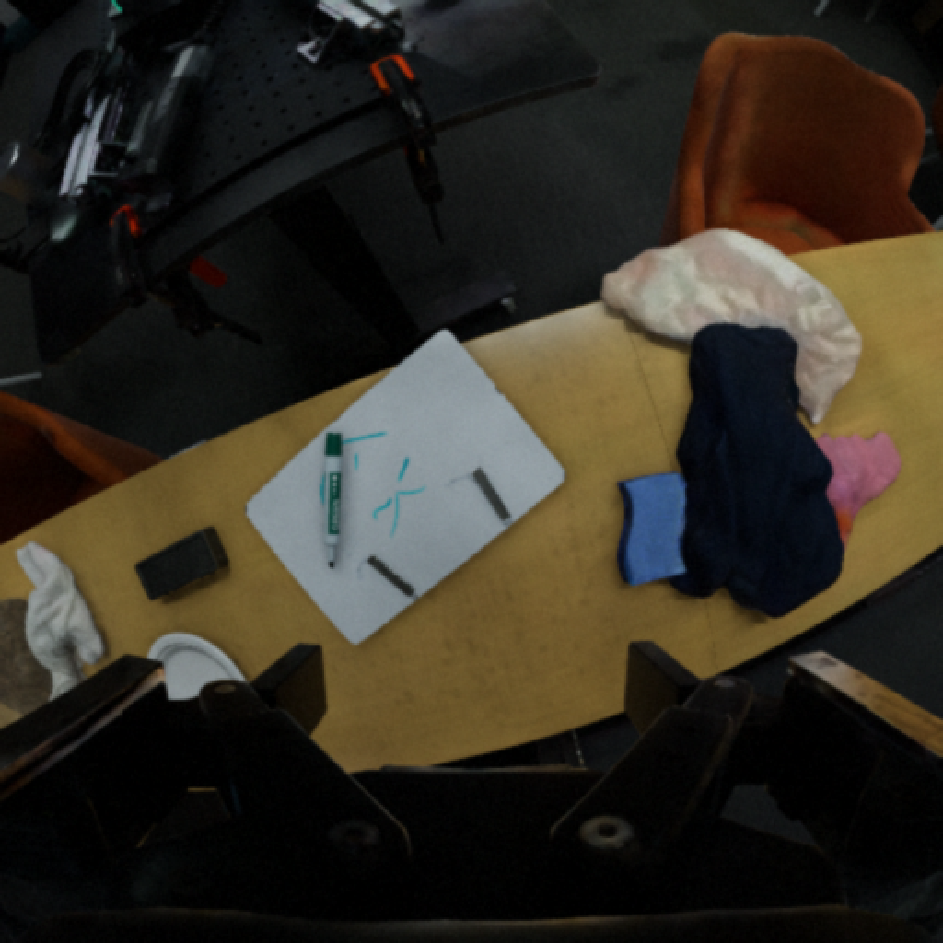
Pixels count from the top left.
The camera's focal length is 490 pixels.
* **fingertip move to the dark navy cloth seen at (739, 535):** right by 26.8 cm, then up by 0.8 cm, then forward by 29.6 cm
* **Image up/down needed from the gripper axis for the green marker seen at (332, 474):** up
* **fingertips to the blue sponge seen at (658, 558):** 38.8 cm
* **gripper-frame vertical shift to the whiteboard seen at (446, 446):** up by 9.9 cm
* **forward gap from fingertips along the gripper's axis to the whiteboard seen at (446, 446):** 34.8 cm
